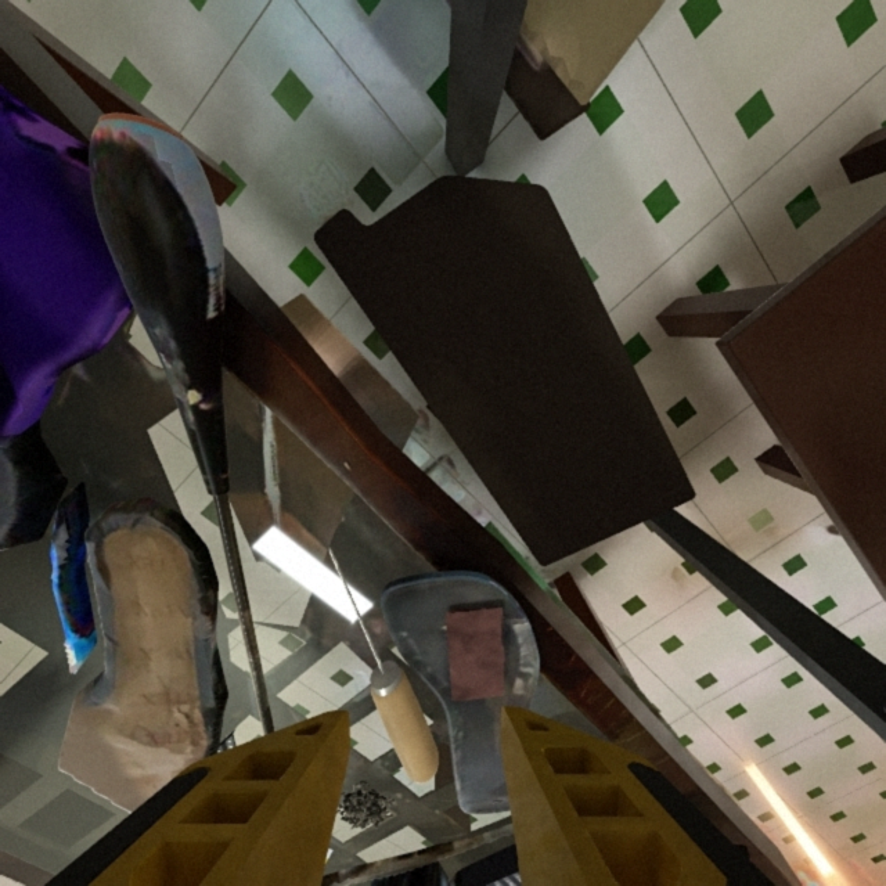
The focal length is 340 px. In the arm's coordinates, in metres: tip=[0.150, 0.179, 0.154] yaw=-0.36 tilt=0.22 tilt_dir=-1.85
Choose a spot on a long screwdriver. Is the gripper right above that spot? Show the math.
Long screwdriver: at (161, 218)
Spot straight below the gripper: (431, 541)
Gap right in the image ~ -0.085 m
Gap up in the image ~ 0.143 m
Image right, in the arm's axes = (cos(yaw), sin(yaw)) = (cos(-0.36), sin(-0.36)) = (0.936, -0.352)
Image up, in the arm's axes = (-sin(yaw), cos(yaw)) = (0.352, 0.936)
Move = gap right * image right + gap up * image up = -0.085 * (0.936, -0.352) + 0.143 * (0.352, 0.936) = (-0.029, 0.164) m
Target = tip + move = (0.150, 0.179) + (-0.029, 0.164) = (0.121, 0.343) m
Distance to move = sqrt((-0.029)**2 + 0.164**2) = 0.167 m
Lined up (within 0.02 m)? 0.167 >= 0.02, so no
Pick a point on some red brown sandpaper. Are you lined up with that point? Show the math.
Red brown sandpaper: at (482, 636)
Spot straight below the gripper: (431, 541)
Gap right in the image ~ 0.028 m
Gap up in the image ~ -0.048 m
Image right, in the arm's axes = (cos(yaw), sin(yaw)) = (cos(-0.36), sin(-0.36)) = (0.936, -0.352)
Image up, in the arm's axes = (-sin(yaw), cos(yaw)) = (0.352, 0.936)
Move = gap right * image right + gap up * image up = 0.028 * (0.936, -0.352) + (-0.048) * (0.352, 0.936) = (0.009, -0.055) m
Target = tip + move = (0.150, 0.179) + (0.009, -0.055) = (0.159, 0.124) m
Distance to move = sqrt(0.009**2 + (-0.055)**2) = 0.056 m
Lined up (within 0.02 m)? 0.056 >= 0.02, so no
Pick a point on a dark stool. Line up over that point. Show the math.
Dark stool: at (553, 461)
Spot straight below the gripper: (431, 541)
Gap right in the image ~ 0.135 m
Gap up in the image ~ -0.032 m, after correcting for the viewing angle (in raw pixels, the point is above the landing spot)
Image right, in the arm's axes = (cos(yaw), sin(yaw)) = (cos(-0.36), sin(-0.36)) = (0.936, -0.352)
Image up, in the arm's axes = (-sin(yaw), cos(yaw)) = (0.352, 0.936)
Move = gap right * image right + gap up * image up = 0.135 * (0.936, -0.352) + (-0.032) * (0.352, 0.936) = (0.115, -0.077) m
Target = tip + move = (0.150, 0.179) + (0.115, -0.077) = (0.265, 0.102) m
Distance to move = sqrt(0.115**2 + (-0.077)**2) = 0.138 m
Lined up to begin with (within 0.02 m)? 0.138 >= 0.02, so no
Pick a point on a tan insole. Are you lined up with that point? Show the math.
Tan insole: at (151, 738)
Spot straight below the gripper: (431, 541)
Gap right in the image ~ -0.169 m
Gap up in the image ~ -0.124 m
Image right, in the arm's axes = (cos(yaw), sin(yaw)) = (cos(-0.36), sin(-0.36)) = (0.936, -0.352)
Image up, in the arm's axes = (-sin(yaw), cos(yaw)) = (0.352, 0.936)
Move = gap right * image right + gap up * image up = -0.169 * (0.936, -0.352) + (-0.124) * (0.352, 0.936) = (-0.202, -0.057) m
Target = tip + move = (0.150, 0.179) + (-0.202, -0.057) = (-0.052, 0.122) m
Distance to move = sqrt((-0.202)**2 + (-0.057)**2) = 0.210 m
Lined up (within 0.02 m)? 0.210 >= 0.02, so no
